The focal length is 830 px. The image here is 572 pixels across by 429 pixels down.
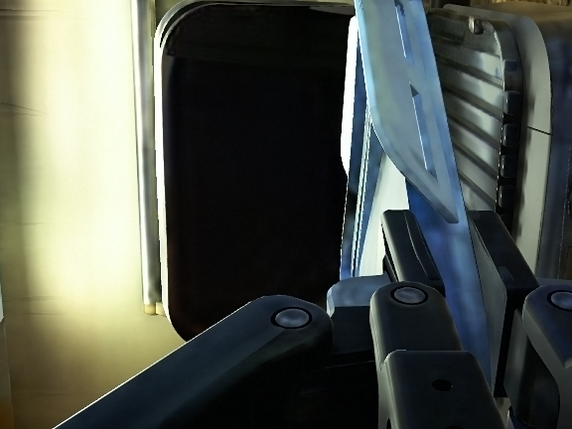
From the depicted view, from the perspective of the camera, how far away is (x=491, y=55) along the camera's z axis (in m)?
0.460

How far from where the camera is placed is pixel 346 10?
2.144ft

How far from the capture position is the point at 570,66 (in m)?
0.411

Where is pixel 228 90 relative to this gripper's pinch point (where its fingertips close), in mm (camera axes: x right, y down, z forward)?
(-75, -104, 474)

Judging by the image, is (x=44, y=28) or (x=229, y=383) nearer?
(x=229, y=383)

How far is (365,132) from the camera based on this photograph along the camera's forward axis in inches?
11.92

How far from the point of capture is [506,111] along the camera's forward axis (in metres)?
0.431

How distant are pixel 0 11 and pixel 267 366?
726mm

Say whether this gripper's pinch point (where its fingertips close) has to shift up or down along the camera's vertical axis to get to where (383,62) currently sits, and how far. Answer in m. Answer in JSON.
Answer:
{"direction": "up", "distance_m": 0.039}

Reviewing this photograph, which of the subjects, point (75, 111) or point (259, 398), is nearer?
point (259, 398)

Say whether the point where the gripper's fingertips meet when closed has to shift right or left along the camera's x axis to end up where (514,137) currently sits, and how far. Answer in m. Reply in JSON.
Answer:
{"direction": "right", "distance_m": 0.090}

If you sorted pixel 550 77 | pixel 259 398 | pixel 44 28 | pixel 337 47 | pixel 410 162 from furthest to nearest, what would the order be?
pixel 44 28 > pixel 337 47 > pixel 550 77 > pixel 410 162 > pixel 259 398

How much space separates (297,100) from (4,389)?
1.488ft

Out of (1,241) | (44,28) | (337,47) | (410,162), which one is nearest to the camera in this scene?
(410,162)

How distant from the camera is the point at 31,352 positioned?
0.862 metres

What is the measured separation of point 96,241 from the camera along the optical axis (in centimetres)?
83.0

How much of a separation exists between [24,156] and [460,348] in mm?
744

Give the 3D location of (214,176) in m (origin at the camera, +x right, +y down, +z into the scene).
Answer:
(-0.057, -0.030, 0.662)

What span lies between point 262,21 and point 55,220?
317 mm

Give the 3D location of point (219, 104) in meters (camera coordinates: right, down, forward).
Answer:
(-0.051, -0.085, 0.647)

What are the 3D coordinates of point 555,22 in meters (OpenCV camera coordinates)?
(0.143, -0.102, 0.434)

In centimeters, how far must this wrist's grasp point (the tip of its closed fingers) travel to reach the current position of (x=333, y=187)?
52.0

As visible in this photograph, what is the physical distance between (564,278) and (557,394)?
1.048ft

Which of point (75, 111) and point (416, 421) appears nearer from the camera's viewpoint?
point (416, 421)

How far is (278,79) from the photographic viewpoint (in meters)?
0.654

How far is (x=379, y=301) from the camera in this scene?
0.409 feet

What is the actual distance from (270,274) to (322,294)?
5.1 centimetres
